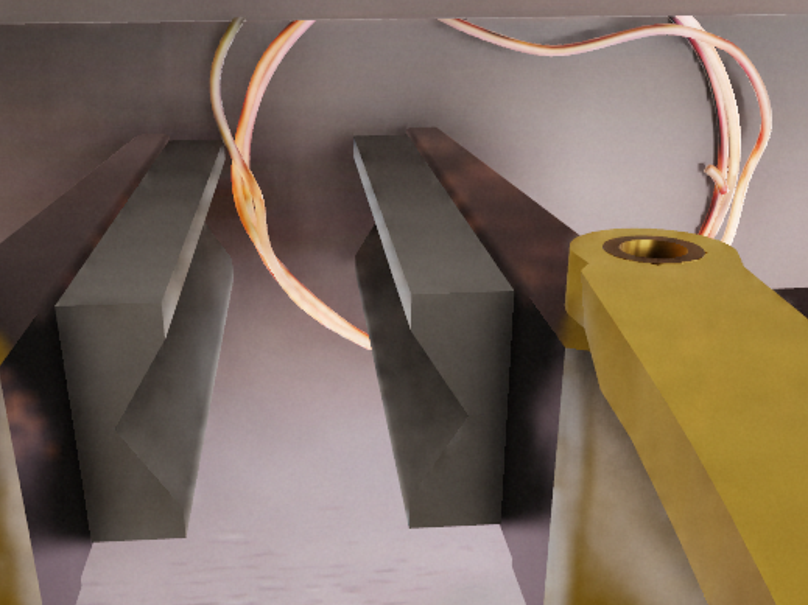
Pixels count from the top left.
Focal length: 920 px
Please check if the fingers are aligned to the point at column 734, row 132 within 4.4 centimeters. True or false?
False.
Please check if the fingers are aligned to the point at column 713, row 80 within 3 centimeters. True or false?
False.
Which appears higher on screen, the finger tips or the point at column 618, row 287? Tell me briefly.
The finger tips are higher in the picture.
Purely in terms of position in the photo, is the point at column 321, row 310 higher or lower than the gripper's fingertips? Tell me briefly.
The point at column 321, row 310 is lower in the photo.
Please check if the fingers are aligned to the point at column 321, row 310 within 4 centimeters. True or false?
True.
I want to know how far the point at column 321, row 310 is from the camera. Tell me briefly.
Its depth is about 14.2 centimeters.
